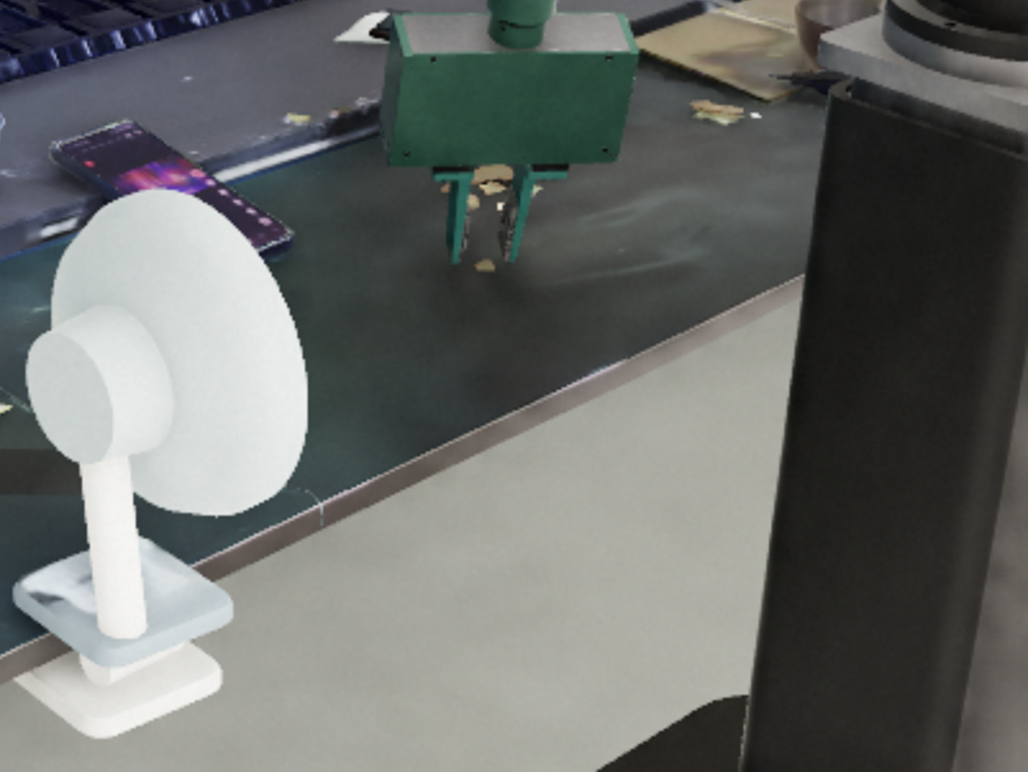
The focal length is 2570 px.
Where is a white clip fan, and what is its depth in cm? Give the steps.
Position in the image: (126, 350)
Edge pixels: (148, 720), (178, 192)
Size in pixels = sqrt((178 - 148)^2 + (720 - 192)^2) = 529 px
Real size ≈ 26.6 cm
Distance from the camera = focal length * real size / size in pixels = 2570 * 26.6 / 529 = 129.2 cm
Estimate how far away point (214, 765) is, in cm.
247.7
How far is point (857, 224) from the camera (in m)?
1.389
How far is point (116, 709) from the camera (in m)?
1.275
